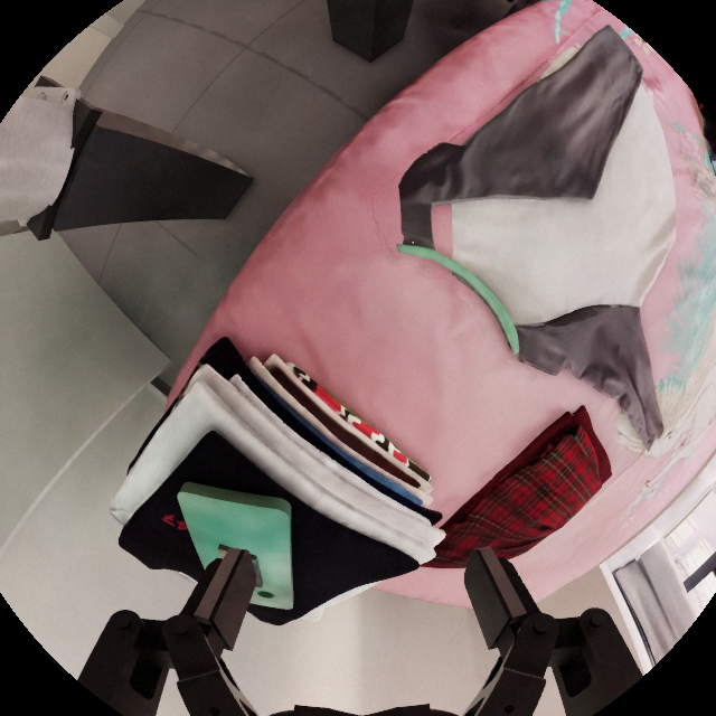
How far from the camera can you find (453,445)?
1.066 ft

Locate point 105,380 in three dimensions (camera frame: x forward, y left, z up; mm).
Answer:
(612, 707, -64)

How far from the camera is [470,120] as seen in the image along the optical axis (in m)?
0.18

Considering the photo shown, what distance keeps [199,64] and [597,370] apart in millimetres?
1211

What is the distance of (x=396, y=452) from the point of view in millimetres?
306

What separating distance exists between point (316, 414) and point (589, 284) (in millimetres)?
307

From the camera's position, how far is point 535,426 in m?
0.32

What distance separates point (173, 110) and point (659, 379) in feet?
4.36

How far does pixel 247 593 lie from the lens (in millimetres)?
81

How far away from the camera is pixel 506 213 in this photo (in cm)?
21.1

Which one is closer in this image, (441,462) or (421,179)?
(421,179)

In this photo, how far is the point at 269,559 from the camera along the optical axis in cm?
18.5

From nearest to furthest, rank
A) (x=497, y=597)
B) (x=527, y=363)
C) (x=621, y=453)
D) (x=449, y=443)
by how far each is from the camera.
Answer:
(x=497, y=597), (x=527, y=363), (x=449, y=443), (x=621, y=453)

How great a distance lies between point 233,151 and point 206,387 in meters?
0.78

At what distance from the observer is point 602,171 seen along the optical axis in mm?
173

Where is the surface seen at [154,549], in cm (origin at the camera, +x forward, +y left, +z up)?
(20.1, 20.3, -19.2)

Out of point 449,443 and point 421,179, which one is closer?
point 421,179

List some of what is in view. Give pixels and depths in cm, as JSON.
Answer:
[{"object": "green rectangular slab", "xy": [253, 533], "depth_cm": 17.2}, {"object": "red plaid skirt", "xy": [535, 490], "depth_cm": 33.3}]
